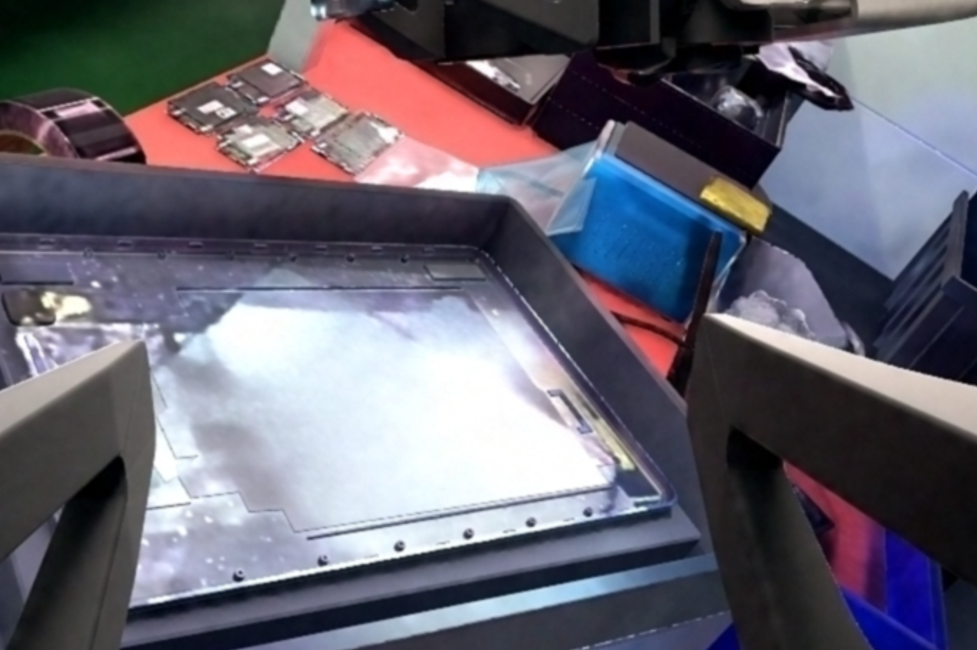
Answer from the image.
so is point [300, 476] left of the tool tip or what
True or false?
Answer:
true
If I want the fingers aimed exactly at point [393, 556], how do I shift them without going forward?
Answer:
0.002 m to the left and 0.174 m down
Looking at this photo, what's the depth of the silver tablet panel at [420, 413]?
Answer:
0.430 m
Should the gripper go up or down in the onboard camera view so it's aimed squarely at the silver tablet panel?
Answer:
down
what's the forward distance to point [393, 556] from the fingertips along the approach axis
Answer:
0.168 m
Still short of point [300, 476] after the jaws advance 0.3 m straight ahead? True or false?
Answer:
false
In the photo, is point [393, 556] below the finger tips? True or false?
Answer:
true
